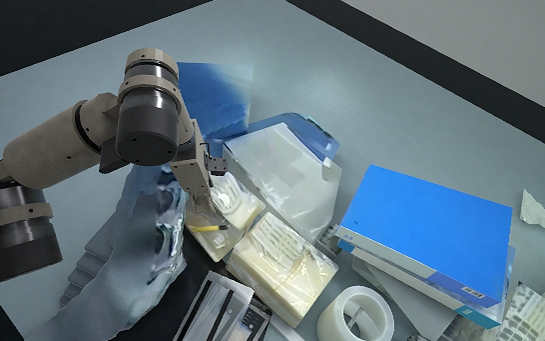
How far is the clear striped sheet at pixel (214, 302) to the cream wrapped pack at pixel (293, 271) in cm?
The distance is about 18 cm.
Guess how far the point at (500, 228) is from the lens. Give it in cm.
Roughly 66 cm.
I want to know how far the point at (378, 203) is from the camera. Give it in cm.
65 cm.
Tell me whether the point at (109, 164) is closer to the camera than the clear striped sheet at pixel (214, 302).
yes
Estimate depth: the point at (185, 184). Give it in cm.
The point at (185, 184) sits about 51 cm away.
